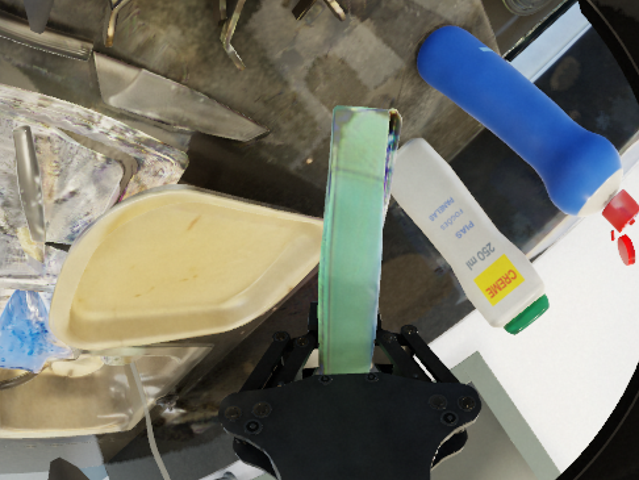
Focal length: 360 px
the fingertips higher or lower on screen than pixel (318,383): Higher.
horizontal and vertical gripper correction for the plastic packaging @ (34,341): 33 cm left, 11 cm down.
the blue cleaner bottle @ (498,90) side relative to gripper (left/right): Right.
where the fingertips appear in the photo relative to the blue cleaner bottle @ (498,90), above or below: Below.
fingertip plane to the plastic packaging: 6 cm.
